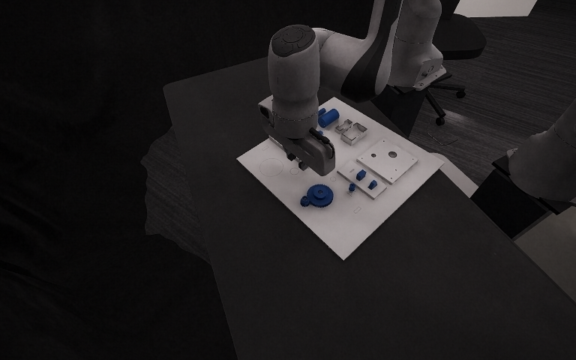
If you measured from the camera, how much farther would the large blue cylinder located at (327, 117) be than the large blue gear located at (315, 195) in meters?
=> Estimated 0.146 m.
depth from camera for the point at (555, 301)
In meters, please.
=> Roughly 0.513 m.
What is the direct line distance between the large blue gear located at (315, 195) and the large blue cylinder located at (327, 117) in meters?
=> Estimated: 0.262 m.
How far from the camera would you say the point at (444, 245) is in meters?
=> About 0.588 m from the camera.
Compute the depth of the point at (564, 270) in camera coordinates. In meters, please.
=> 1.083 m or so.
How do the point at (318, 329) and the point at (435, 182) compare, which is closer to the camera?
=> The point at (318, 329).
